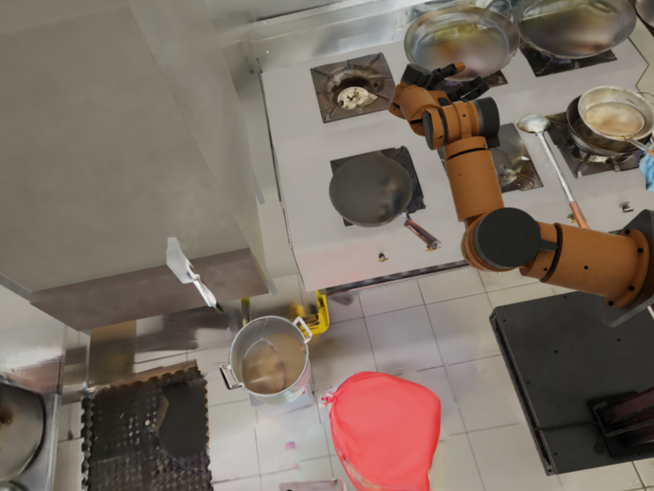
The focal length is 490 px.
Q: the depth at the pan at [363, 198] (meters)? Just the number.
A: 1.77
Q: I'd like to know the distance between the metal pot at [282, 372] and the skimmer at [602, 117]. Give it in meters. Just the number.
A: 1.52
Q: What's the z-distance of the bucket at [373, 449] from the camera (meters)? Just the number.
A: 1.73
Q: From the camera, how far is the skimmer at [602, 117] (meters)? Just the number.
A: 1.79
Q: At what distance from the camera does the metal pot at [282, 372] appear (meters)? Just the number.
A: 1.95
